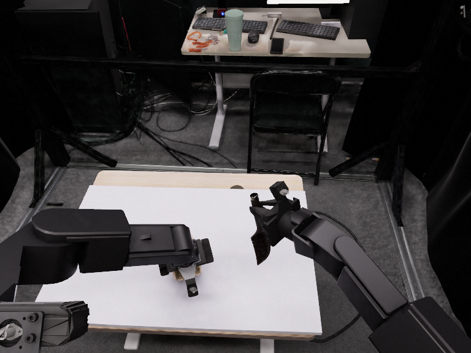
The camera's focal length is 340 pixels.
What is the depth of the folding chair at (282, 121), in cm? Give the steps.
Actual size ≈ 44.0 cm
Edge pixels: (249, 115), (327, 129)
Size in the image = √((327 - 249)² + (129 - 115)²) = 79 px
Depth = focal length × actual size / size in the image = 340 × 44.0 / 79 = 189.4 cm
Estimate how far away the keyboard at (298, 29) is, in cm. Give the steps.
Actual size ≈ 34.6 cm
Edge pixels: (276, 28), (339, 31)
Size in the image = √((339 - 276)² + (31 - 28)²) = 63 px
Depth = focal length × actual size / size in the image = 340 × 34.6 / 63 = 186.7 cm
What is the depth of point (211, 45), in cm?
182.5
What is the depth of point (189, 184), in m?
1.294
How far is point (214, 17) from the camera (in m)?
2.070
